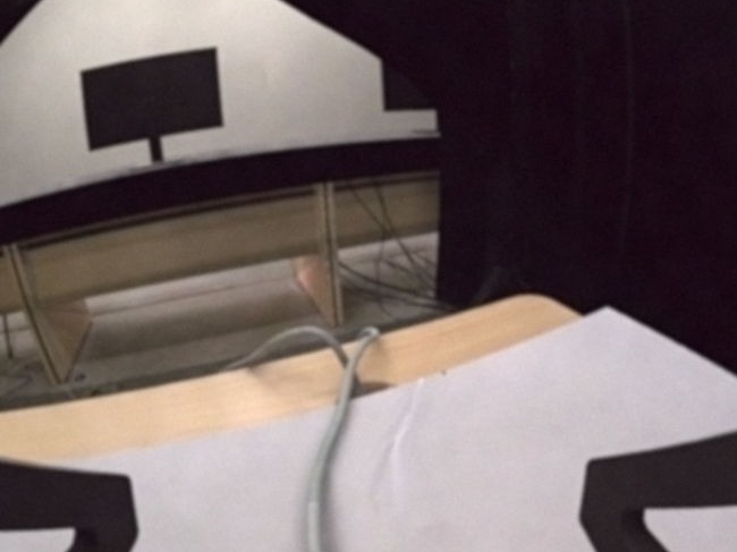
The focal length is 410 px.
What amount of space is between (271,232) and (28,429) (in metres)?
1.32

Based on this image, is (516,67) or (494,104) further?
(494,104)

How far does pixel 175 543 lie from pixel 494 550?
0.505ft

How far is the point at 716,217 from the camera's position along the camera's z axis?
2.447 feet

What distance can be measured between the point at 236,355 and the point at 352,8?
4.284 ft

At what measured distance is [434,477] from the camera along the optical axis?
20.2 centimetres

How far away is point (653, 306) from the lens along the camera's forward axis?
1012mm

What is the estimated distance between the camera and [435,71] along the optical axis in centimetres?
125.3

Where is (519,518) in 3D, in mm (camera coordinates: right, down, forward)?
(75, 120, 170)

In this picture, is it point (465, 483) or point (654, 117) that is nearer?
point (465, 483)

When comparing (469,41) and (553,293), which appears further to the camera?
(553,293)

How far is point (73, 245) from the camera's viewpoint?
1.24m

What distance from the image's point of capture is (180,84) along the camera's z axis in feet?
4.26

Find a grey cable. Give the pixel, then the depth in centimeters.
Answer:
[297, 331], 31.3 centimeters

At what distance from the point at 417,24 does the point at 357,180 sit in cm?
65.5

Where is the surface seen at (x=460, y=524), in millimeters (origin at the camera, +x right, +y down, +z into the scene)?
(46, 120, 172)

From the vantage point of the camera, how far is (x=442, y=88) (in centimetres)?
130.6

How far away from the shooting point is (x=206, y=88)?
134.4cm
